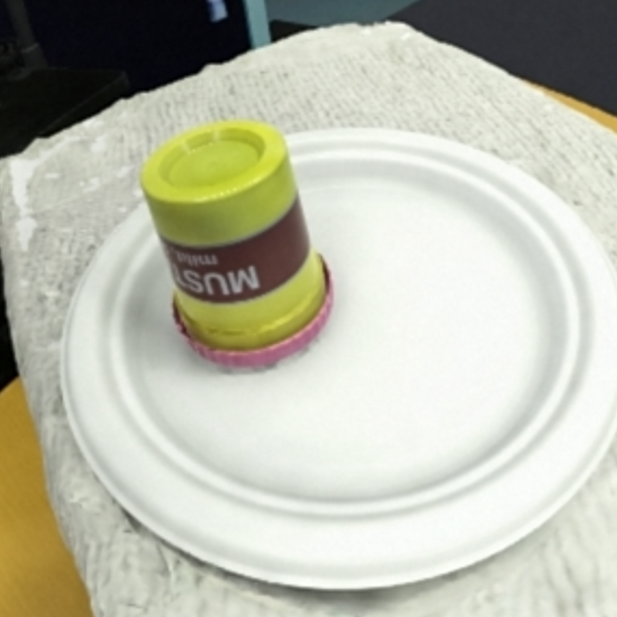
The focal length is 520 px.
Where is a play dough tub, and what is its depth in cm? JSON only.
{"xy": [263, 297], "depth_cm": 13.4}
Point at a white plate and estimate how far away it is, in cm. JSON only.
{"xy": [486, 265], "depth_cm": 15.9}
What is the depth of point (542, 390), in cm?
12.2
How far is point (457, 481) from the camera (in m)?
0.108
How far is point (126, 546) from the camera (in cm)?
11.4
